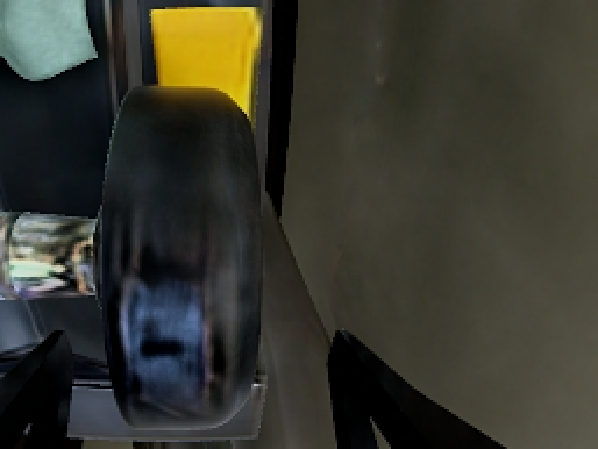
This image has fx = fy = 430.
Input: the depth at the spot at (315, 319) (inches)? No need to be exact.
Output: Approximately 25 in.
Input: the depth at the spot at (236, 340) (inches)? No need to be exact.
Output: Approximately 3 in.
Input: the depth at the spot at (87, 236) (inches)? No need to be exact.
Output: Approximately 5 in.
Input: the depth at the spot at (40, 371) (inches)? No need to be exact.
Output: Approximately 3 in.
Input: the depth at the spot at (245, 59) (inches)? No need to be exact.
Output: Approximately 6 in.
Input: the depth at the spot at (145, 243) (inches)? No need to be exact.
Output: Approximately 3 in.
